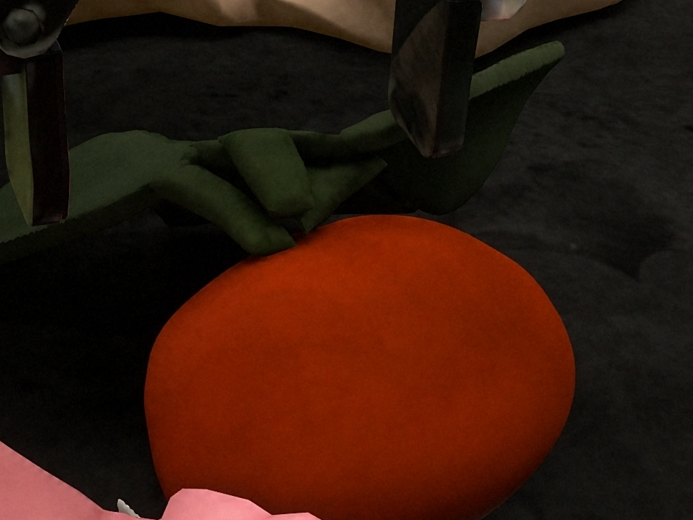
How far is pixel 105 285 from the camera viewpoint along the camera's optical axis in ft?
1.250

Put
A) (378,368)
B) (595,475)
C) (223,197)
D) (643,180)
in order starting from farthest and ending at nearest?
1. (643,180)
2. (595,475)
3. (223,197)
4. (378,368)

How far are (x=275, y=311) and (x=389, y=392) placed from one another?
0.084ft

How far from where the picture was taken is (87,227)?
1.089 ft

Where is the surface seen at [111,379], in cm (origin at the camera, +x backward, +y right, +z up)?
(-35.5, -5.3, -2.7)

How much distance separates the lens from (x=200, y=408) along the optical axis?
11.06 inches

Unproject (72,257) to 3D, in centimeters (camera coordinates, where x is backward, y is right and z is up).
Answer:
(-38.9, -6.8, 0.1)

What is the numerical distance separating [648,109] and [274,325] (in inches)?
8.45

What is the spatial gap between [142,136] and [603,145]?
137 mm

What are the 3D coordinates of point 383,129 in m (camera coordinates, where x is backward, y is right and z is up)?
(-0.333, 0.008, 0.028)

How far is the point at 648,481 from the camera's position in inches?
13.42

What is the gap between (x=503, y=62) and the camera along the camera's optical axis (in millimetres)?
358

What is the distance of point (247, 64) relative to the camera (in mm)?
463

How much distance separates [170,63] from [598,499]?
196 millimetres

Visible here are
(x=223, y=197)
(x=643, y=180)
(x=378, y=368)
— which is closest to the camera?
(x=378, y=368)

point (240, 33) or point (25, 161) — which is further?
point (240, 33)

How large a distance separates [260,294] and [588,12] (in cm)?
24.4

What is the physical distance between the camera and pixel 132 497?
32.8 cm

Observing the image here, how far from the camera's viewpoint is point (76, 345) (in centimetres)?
36.3

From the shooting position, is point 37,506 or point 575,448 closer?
point 37,506

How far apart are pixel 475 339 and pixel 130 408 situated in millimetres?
101

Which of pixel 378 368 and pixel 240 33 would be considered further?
pixel 240 33

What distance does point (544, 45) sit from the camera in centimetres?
37.0
